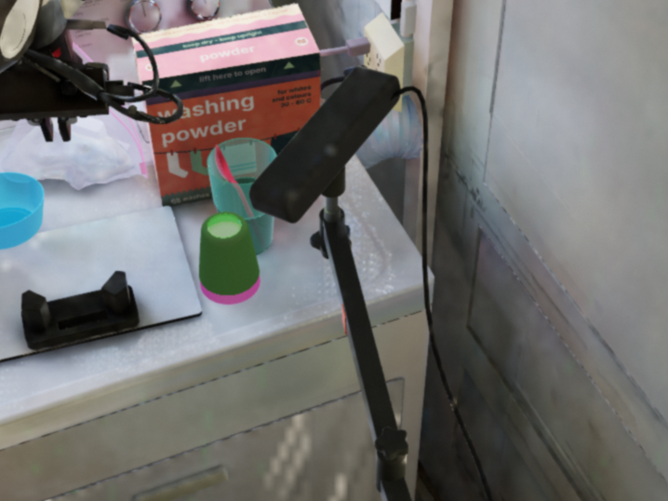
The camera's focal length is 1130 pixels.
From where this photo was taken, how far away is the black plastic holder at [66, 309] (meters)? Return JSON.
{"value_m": 1.4}

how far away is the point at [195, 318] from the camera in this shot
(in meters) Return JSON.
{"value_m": 1.4}

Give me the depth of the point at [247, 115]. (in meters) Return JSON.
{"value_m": 1.5}

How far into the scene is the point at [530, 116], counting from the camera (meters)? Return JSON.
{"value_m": 1.4}

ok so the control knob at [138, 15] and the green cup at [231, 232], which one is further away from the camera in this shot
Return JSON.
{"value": "control knob"}

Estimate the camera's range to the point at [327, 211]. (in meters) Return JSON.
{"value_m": 1.0}

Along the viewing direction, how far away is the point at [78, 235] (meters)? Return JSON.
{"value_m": 1.5}

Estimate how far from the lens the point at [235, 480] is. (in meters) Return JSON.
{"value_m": 1.6}

